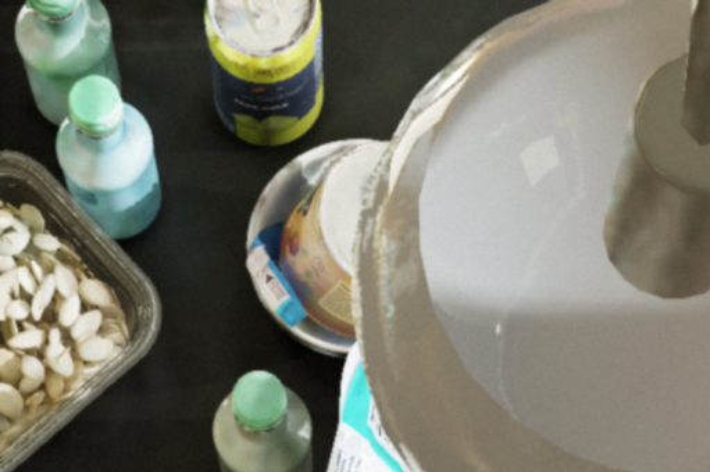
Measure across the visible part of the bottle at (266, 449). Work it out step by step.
True size ~ 4.6 cm
Opposite edges: (218, 456), (310, 444)
Size in pixels = sqrt((310 - 218)**2 + (456 - 444)**2) = 93 px
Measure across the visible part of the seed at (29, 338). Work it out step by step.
True size ~ 1.9 cm
Opposite edges: (8, 342), (45, 336)
Size in pixels = sqrt((45 - 8)**2 + (342 - 336)**2) = 37 px
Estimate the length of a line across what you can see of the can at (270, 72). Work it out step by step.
True size ~ 5.7 cm
Opposite edges: (211, 72), (322, 72)
Size in pixels = 322 - 211 = 111 px
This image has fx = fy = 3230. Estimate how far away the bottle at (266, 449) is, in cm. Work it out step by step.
Distance = focal length * true size / size in pixels = 3230 * 4.6 / 93 = 159.8 cm
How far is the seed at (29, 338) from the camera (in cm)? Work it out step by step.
Distance = focal length * true size / size in pixels = 3230 * 1.9 / 37 = 165.9 cm
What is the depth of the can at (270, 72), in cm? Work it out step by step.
Distance = focal length * true size / size in pixels = 3230 * 5.7 / 111 = 165.9 cm
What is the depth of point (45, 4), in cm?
157.2
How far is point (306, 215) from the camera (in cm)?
162.4
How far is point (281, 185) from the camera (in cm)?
166.2
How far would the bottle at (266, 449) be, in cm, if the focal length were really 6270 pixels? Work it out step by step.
Distance = focal length * true size / size in pixels = 6270 * 4.6 / 93 = 310.1 cm
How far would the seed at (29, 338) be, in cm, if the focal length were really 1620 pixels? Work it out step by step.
Distance = focal length * true size / size in pixels = 1620 * 1.9 / 37 = 83.2 cm
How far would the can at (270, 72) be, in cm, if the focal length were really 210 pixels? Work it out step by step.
Distance = focal length * true size / size in pixels = 210 * 5.7 / 111 = 10.8 cm
